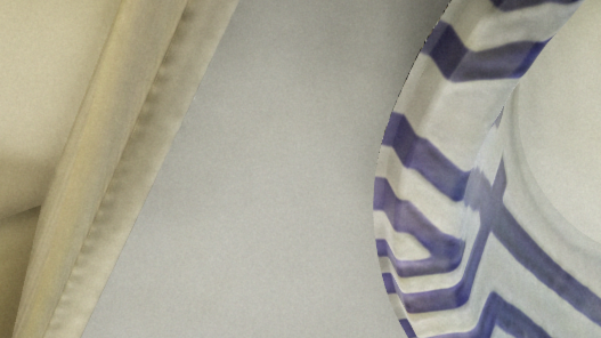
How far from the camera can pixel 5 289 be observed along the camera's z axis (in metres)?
0.169

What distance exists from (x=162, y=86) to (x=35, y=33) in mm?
71

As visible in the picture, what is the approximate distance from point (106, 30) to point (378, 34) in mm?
46

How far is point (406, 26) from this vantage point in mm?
167

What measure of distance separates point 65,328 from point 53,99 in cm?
6.0

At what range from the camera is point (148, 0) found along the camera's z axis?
0.393ft

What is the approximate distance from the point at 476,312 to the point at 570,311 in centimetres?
3.5

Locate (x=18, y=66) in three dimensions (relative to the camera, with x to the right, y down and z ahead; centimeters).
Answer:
(-4.7, -1.7, 16.3)

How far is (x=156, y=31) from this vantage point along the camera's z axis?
0.343 ft

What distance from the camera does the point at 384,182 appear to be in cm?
14.5

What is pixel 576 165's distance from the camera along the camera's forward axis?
186 millimetres

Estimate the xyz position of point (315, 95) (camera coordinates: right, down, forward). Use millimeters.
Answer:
(3, -13, 175)

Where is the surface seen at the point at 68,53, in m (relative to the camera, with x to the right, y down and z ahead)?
(-0.039, -0.019, 0.161)

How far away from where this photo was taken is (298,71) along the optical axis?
0.561 ft

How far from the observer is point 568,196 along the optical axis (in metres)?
0.188

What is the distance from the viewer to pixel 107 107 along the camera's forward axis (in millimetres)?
127
